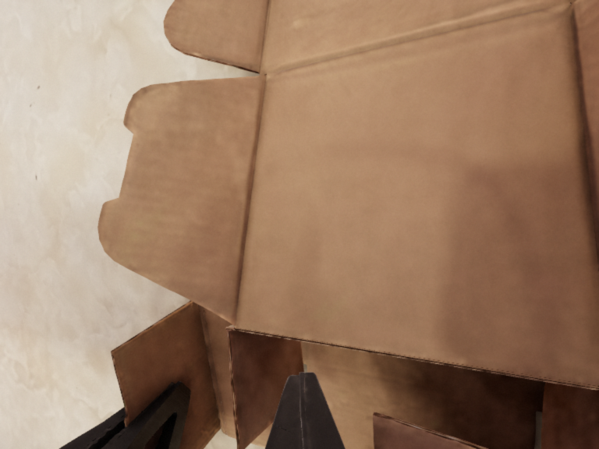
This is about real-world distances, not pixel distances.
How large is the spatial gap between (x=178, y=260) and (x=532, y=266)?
0.10m

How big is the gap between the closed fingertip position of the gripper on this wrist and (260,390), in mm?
33

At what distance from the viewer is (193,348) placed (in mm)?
187

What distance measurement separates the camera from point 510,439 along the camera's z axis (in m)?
0.13

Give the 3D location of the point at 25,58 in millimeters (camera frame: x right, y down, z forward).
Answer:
(-223, -135, 253)

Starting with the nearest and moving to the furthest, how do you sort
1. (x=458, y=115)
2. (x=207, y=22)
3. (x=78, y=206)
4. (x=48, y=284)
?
(x=458, y=115), (x=207, y=22), (x=78, y=206), (x=48, y=284)

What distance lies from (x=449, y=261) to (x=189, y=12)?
140mm

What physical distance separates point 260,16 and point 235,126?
55mm

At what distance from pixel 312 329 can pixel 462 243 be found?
5.0 cm

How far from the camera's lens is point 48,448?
0.32 meters

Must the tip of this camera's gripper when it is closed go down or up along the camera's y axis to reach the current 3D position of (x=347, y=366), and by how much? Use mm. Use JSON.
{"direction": "down", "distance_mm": 22}

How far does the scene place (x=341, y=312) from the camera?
0.309ft

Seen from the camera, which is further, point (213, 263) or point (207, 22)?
point (207, 22)

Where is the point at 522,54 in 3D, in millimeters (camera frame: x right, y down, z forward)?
(64, -49, 89)

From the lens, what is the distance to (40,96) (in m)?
0.25

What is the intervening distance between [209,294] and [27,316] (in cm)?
31.3

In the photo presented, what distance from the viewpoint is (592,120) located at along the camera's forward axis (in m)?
0.08

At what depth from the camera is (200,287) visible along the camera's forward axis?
10.6 cm

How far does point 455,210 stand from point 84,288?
0.938 ft

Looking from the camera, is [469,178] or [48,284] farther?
[48,284]

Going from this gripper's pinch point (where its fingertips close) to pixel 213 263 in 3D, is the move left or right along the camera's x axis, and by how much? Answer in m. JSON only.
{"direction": "left", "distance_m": 0.030}

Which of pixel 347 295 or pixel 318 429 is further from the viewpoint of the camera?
pixel 347 295

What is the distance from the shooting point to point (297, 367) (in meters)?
0.15

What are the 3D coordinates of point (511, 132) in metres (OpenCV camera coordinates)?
(0.058, -0.025, 0.086)

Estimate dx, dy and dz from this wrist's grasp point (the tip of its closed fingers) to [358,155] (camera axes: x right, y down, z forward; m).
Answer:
(0.019, -0.074, 0.008)

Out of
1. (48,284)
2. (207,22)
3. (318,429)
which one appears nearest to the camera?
(318,429)

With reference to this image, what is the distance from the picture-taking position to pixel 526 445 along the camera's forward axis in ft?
0.43
